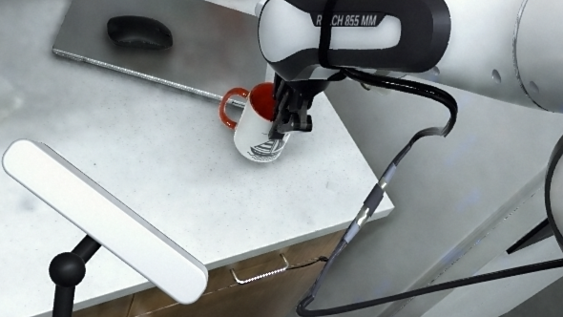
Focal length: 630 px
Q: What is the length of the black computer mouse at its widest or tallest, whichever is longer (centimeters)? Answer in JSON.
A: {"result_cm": 10.9}
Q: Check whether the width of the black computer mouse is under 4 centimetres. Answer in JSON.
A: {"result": false}
